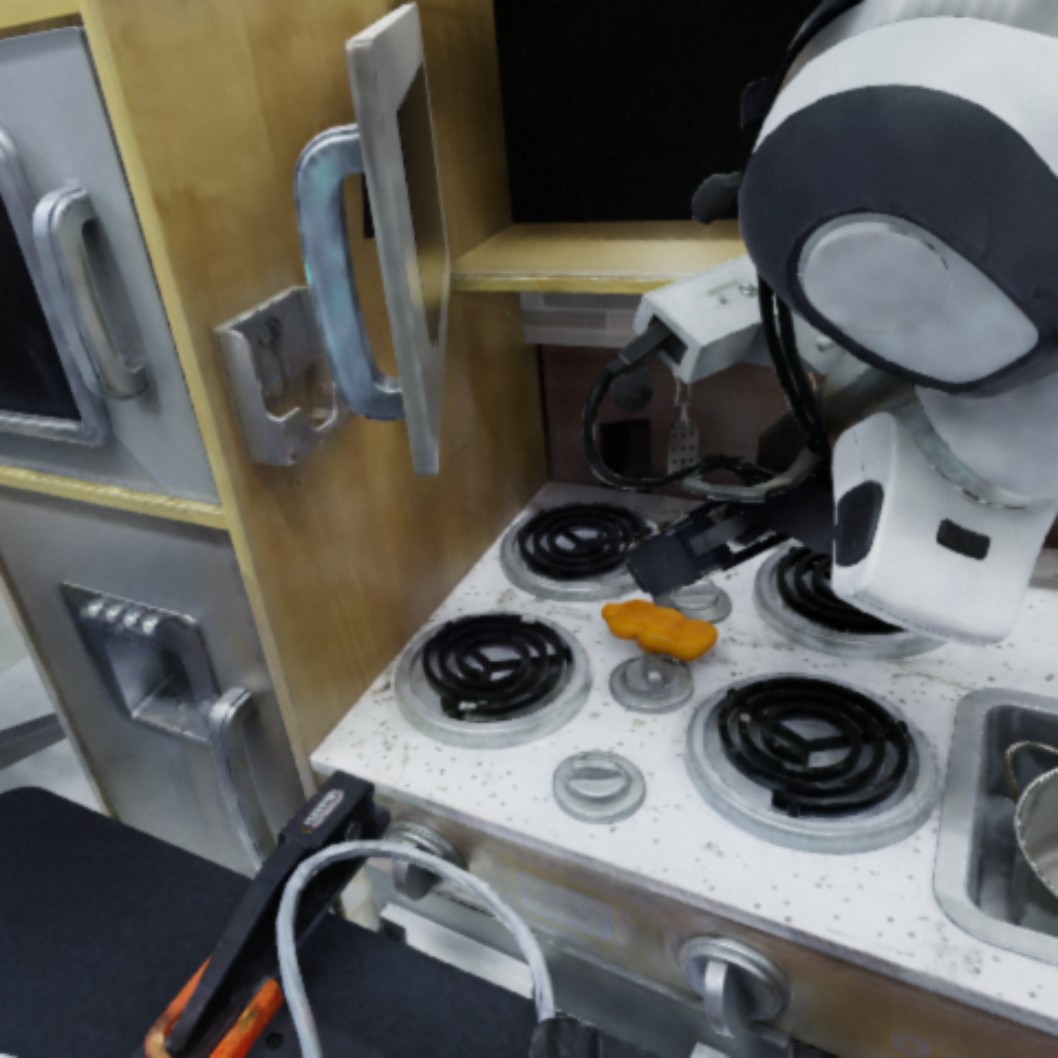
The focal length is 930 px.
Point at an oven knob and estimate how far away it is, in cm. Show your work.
Position in the image: (737, 1003)
Opposite edges: (703, 1001), (761, 972)
Size in the image = √((761 − 703)² + (1001 − 972)²) = 65 px
Actual size ≈ 3.3 cm
Distance from the camera = focal length × actual size / size in the image = 930 × 3.3 / 65 = 47.2 cm
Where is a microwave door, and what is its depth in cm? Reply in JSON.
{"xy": [378, 150], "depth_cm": 31.0}
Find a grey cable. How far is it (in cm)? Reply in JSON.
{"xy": [547, 1006], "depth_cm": 25.5}
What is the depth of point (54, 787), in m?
1.441
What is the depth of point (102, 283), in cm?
47.1
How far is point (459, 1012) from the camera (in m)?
0.295
